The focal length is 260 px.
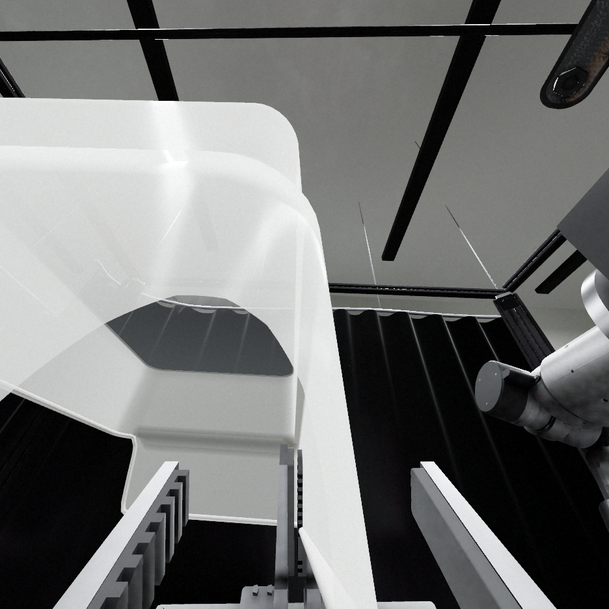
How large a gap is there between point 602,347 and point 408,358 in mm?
1378

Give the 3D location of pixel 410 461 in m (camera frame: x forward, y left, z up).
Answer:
(1.322, -0.466, -0.668)

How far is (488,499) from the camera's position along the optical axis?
1.265 meters

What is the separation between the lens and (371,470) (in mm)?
1309

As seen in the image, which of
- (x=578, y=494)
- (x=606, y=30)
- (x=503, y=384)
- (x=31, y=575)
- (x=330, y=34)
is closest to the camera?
(x=606, y=30)

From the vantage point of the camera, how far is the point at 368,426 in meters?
1.419

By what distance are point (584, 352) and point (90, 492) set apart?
1733 mm

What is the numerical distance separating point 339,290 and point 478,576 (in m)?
1.415

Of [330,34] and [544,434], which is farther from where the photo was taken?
[330,34]

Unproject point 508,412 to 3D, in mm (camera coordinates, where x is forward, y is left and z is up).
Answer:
(372, -259, -127)

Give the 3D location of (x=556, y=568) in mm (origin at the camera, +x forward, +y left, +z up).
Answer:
(1172, -923, -936)

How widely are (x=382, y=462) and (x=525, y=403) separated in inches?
43.77

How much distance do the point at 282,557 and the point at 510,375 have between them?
1.153ft

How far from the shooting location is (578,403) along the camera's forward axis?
1.013ft

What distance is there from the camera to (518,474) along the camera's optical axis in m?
1.345

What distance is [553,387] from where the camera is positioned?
0.327m

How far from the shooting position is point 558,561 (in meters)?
1.183

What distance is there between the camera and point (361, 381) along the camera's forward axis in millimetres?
1556

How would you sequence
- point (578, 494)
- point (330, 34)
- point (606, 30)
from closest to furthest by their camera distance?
point (606, 30), point (330, 34), point (578, 494)

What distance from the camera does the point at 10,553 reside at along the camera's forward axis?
1078 millimetres

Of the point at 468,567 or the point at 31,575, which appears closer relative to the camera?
the point at 468,567

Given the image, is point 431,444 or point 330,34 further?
point 431,444

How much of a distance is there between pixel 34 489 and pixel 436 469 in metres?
1.778
